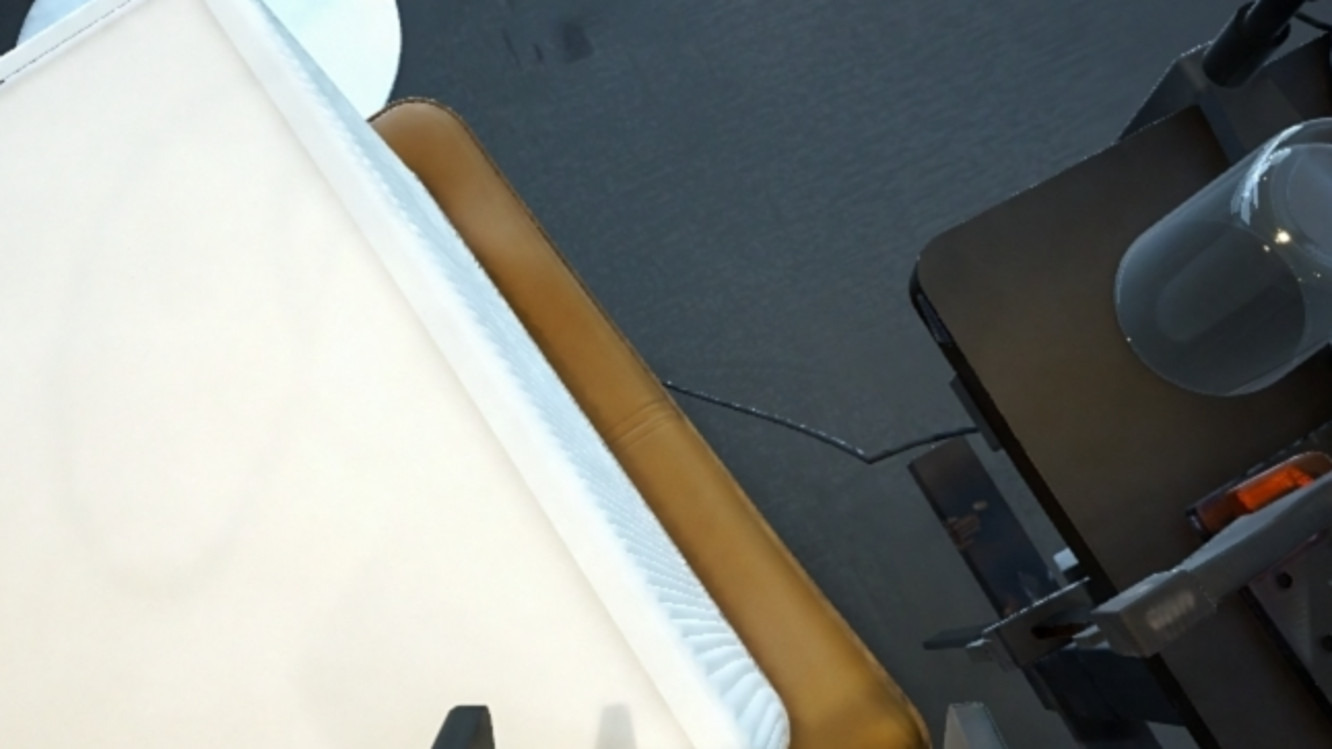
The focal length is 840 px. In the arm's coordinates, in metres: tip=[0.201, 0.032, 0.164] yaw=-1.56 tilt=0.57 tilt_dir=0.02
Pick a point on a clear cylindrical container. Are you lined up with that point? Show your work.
Clear cylindrical container: at (1254, 275)
Where the gripper would land: (719, 688)
Gap right in the picture: about 0.170 m
Gap up in the picture: about 0.126 m
Picture right, in the arm's axes = (cos(yaw), sin(yaw)) = (cos(-1.56), sin(-1.56)) = (0.011, -1.000)
Picture up, in the arm's axes = (-sin(yaw), cos(yaw)) = (1.000, 0.011)
Move = gap right * picture right + gap up * picture up = 0.170 * (0.011, -1.000) + 0.126 * (1.000, 0.011) = (0.128, -0.169) m
Goal = tip + move = (0.201, 0.032) + (0.128, -0.169) = (0.329, -0.137) m
Distance to move = sqrt(0.128^2 + (-0.169)^2) = 0.212 m
Lined up (within 0.02 m)? 0.212 >= 0.02, so no
